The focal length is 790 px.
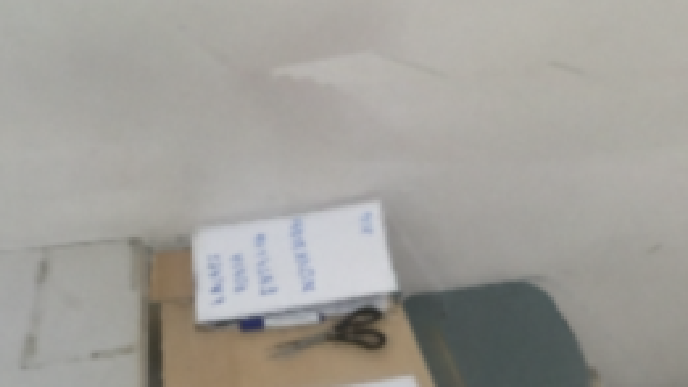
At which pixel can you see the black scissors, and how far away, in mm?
[317, 340], 1280 mm

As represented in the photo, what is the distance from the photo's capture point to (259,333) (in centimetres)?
129.5

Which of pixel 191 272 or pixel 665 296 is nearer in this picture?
pixel 191 272

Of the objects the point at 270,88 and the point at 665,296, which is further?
the point at 665,296

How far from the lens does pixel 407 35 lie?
132.1 centimetres

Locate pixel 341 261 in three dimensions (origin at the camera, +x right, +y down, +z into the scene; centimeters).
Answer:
(-0.4, 11.5, 136.8)

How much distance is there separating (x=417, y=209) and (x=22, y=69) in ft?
2.451

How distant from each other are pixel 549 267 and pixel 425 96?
53.8cm

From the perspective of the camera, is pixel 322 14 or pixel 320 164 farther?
pixel 320 164

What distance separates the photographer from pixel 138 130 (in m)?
1.319

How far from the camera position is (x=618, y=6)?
4.507 feet

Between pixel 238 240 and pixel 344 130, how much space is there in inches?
10.65

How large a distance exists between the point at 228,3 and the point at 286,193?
381 millimetres

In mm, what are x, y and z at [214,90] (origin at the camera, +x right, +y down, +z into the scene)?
(-213, -171, 1306)

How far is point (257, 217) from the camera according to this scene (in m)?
1.470

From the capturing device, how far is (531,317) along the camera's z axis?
5.235 ft

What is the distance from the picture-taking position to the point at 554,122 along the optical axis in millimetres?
1489

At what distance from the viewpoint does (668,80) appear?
148.9cm
